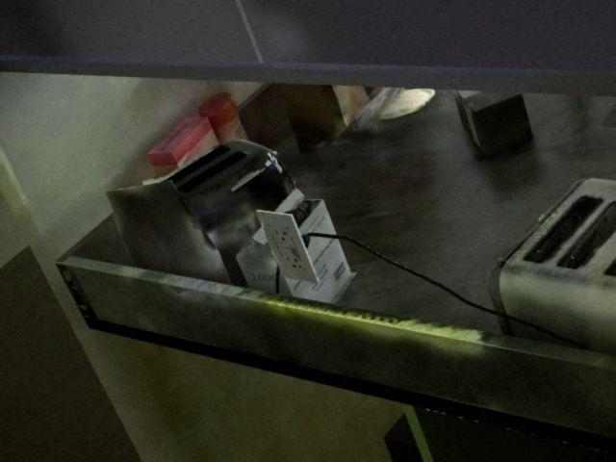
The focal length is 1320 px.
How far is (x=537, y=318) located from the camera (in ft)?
5.10

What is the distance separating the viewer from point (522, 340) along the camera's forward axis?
1.57 m

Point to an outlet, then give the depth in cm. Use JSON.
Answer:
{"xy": [275, 224], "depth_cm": 170.9}

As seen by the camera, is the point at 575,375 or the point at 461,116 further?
the point at 461,116

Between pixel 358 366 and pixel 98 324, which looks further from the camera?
pixel 98 324

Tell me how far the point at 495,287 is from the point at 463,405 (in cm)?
19.8

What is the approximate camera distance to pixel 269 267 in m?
1.88

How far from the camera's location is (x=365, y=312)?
5.689 ft

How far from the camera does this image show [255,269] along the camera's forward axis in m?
1.89

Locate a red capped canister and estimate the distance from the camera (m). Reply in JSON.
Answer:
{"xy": [221, 107], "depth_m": 2.285}

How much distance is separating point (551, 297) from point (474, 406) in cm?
22.8

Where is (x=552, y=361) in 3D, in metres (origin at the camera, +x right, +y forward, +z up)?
(0.283, 1.532, -0.151)

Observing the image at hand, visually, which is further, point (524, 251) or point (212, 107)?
point (212, 107)

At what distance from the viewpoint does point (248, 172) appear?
6.599ft

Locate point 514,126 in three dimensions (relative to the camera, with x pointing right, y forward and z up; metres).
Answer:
(0.338, 2.167, 0.171)

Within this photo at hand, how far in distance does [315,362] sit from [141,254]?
1.188ft

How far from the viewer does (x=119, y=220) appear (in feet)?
6.67

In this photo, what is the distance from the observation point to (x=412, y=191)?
7.126 feet

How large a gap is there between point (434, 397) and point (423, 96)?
33.11 inches
